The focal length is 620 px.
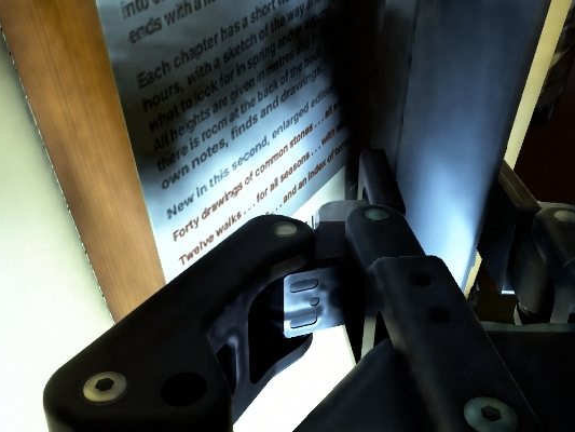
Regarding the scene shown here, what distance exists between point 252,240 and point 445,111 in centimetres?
4.8

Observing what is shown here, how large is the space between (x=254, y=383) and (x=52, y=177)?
0.066 metres

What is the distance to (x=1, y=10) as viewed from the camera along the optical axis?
0.109 m

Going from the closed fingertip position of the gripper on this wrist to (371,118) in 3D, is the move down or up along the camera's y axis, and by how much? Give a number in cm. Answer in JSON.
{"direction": "up", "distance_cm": 2.0}

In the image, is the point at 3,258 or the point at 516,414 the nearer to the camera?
the point at 516,414

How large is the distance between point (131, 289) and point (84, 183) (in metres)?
0.032

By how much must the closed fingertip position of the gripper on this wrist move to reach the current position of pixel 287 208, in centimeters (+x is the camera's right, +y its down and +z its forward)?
(-3.7, 0.7, 0.0)

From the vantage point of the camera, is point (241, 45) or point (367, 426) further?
point (241, 45)

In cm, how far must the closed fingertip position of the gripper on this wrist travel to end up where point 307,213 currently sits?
3.4

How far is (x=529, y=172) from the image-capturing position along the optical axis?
6.283 feet

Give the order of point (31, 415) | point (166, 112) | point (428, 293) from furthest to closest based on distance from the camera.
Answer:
point (31, 415) > point (166, 112) > point (428, 293)

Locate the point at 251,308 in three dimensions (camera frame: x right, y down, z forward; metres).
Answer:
(-0.007, 0.019, 0.125)

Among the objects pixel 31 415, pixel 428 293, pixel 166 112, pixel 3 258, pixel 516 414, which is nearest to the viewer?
pixel 516 414

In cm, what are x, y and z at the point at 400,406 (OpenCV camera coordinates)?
(1.4, 2.4, 7.8)

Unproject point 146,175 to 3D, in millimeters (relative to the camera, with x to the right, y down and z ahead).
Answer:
(-27, -8, 116)

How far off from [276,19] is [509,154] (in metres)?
0.417

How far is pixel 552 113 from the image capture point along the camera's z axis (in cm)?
182.4

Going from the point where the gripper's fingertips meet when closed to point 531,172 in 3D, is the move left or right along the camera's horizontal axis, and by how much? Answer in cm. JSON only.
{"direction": "right", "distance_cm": 72.5}

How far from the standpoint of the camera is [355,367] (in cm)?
8.8

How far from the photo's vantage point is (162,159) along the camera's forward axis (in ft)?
0.387

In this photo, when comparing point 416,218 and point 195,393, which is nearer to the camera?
point 195,393

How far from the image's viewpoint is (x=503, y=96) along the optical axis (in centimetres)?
12.1

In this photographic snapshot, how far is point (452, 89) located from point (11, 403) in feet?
0.416

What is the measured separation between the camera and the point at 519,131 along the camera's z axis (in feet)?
1.639

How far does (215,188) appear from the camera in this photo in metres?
0.135

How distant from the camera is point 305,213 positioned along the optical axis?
0.175 metres
